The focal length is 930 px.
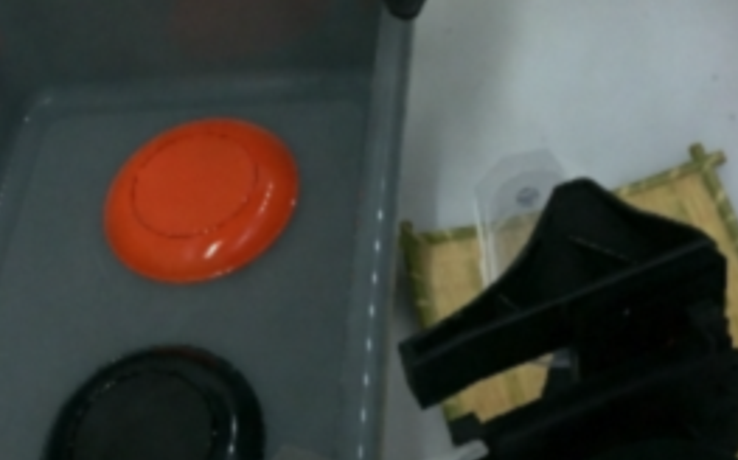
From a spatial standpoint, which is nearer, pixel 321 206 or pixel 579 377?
pixel 579 377

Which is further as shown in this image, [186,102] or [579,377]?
[186,102]

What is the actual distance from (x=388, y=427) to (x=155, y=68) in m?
0.37

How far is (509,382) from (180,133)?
321 millimetres

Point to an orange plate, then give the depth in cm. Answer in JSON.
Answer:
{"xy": [186, 208], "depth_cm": 68.1}

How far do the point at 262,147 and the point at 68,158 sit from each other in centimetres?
17.2

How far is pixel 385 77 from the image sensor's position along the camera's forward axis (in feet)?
1.81

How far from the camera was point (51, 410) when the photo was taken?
0.62 meters

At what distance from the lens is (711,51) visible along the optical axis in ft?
2.37

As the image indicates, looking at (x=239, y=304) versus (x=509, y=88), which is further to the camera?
(x=509, y=88)

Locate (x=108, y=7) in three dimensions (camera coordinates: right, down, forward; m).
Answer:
(-0.203, -0.173, 0.723)

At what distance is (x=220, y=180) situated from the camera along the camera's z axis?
2.269 feet

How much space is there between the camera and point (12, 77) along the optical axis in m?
0.77

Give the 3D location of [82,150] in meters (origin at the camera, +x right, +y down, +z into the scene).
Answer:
(-0.235, -0.066, 0.756)

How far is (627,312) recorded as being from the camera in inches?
11.13

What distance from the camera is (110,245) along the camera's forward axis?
0.69 metres

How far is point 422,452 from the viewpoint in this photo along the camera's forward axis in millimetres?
573

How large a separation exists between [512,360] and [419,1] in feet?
0.73

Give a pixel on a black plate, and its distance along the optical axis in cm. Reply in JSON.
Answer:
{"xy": [200, 441], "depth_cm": 57.2}
